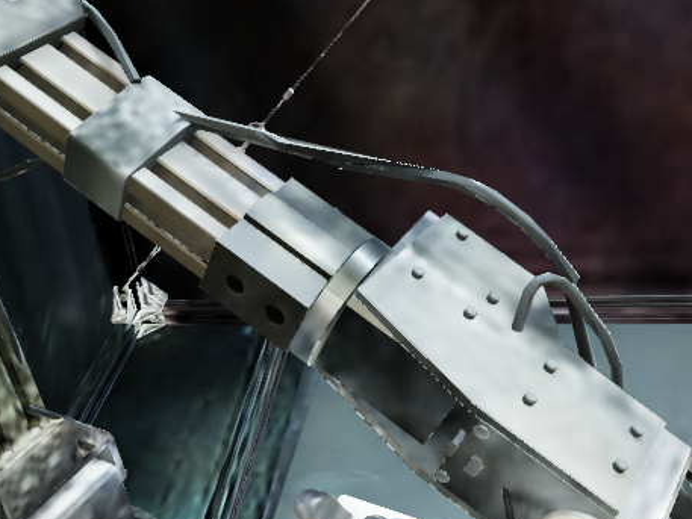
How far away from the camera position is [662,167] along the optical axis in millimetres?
815

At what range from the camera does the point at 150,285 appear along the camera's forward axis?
3.116ft

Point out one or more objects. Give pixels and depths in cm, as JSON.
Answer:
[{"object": "knife", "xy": [321, 507], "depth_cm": 48.6}]

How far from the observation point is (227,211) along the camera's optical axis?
0.291 meters

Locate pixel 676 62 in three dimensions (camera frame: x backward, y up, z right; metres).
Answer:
(-0.767, 0.156, 0.262)

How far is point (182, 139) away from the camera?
0.997 ft

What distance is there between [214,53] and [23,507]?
1.537ft

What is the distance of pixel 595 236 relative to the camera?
858mm

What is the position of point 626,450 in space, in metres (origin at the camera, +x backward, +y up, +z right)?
(-0.268, -0.055, 0.080)

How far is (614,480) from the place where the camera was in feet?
0.848

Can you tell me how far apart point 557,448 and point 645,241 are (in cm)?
63.4

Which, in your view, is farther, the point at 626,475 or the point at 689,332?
the point at 689,332

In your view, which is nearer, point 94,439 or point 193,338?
point 94,439

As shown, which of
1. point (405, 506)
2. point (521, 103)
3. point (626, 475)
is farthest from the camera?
point (521, 103)

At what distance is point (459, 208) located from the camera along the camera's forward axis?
2.822 ft

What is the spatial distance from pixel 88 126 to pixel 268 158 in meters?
0.570

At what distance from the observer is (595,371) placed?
285 mm

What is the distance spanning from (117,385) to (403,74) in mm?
392
